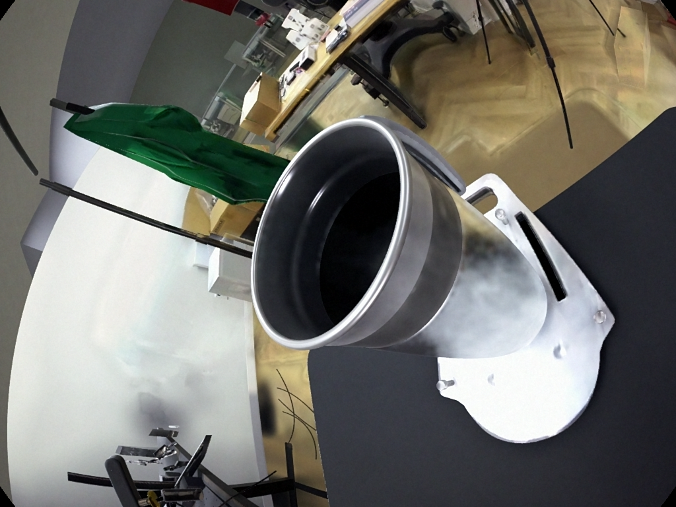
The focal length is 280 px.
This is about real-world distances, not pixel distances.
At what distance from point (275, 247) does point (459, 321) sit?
0.09 metres

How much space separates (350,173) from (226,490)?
0.67 m

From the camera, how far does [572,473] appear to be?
13.9cm

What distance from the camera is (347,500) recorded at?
1.014ft

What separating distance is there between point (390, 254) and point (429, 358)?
28.8 centimetres

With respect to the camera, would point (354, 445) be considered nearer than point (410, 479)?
No

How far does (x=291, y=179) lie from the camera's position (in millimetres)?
124

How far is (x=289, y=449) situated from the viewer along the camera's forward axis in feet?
4.67

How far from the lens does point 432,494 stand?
23.3 cm

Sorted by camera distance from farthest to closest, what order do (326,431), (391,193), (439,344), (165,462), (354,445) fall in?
1. (165,462)
2. (326,431)
3. (354,445)
4. (391,193)
5. (439,344)

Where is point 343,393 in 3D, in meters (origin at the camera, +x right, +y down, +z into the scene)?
(0.008, 0.208, 0.386)

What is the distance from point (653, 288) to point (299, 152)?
0.31 meters

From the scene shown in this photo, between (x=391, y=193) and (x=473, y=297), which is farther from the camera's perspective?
(x=391, y=193)

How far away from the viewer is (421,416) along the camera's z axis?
0.938 feet

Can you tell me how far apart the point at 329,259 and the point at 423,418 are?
25.4cm

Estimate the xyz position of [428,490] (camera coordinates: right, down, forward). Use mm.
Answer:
(107, 279, 238)

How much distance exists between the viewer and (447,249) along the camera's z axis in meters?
0.08

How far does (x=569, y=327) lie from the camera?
0.18m

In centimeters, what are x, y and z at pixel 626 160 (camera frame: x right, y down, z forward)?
(30.1, -9.7, 17.2)

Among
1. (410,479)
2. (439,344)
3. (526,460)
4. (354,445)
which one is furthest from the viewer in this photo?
(354,445)

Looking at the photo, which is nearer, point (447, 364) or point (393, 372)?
point (447, 364)

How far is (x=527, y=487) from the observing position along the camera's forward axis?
165 millimetres

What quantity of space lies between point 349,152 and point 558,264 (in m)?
0.22
